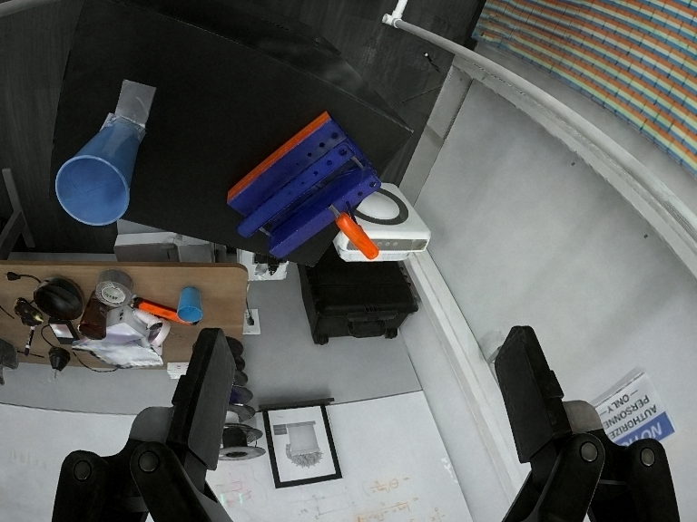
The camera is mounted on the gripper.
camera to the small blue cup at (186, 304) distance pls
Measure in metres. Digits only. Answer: 0.91
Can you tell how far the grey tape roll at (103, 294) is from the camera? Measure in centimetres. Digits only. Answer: 83
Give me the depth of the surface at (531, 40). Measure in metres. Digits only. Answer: 0.91
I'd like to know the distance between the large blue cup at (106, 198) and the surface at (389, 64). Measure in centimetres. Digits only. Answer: 132
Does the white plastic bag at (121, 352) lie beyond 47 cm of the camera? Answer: yes
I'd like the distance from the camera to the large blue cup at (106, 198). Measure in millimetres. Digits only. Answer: 351
